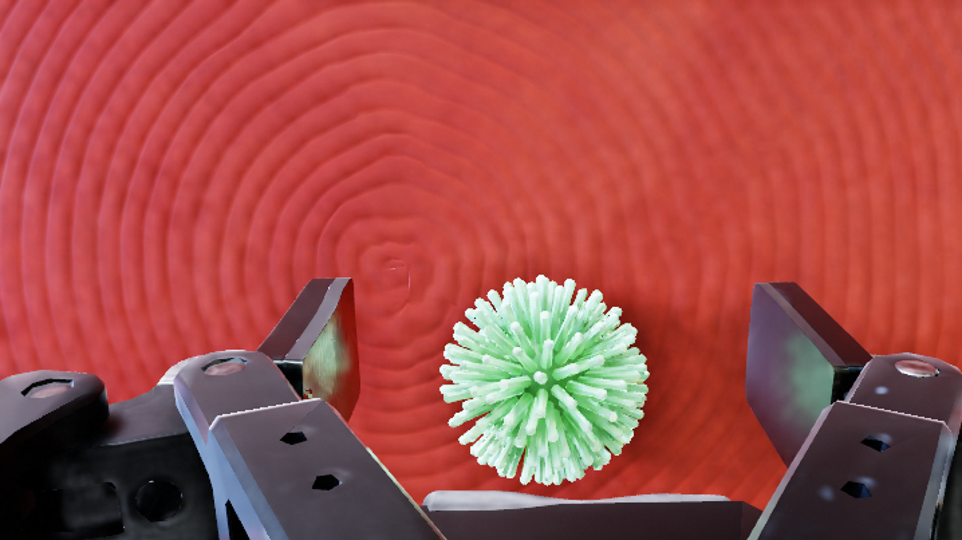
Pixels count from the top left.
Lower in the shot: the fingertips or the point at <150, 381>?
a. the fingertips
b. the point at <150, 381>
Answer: b.
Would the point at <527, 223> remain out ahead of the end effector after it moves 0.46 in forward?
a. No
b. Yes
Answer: b.
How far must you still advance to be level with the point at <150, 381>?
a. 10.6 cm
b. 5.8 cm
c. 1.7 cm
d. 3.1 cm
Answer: c.
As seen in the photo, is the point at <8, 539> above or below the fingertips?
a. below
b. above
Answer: a.
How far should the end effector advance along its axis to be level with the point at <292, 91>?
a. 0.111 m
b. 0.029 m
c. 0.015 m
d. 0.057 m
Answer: b.
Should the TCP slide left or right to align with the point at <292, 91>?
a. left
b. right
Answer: a.
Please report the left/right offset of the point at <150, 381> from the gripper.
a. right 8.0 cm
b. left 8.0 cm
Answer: b.
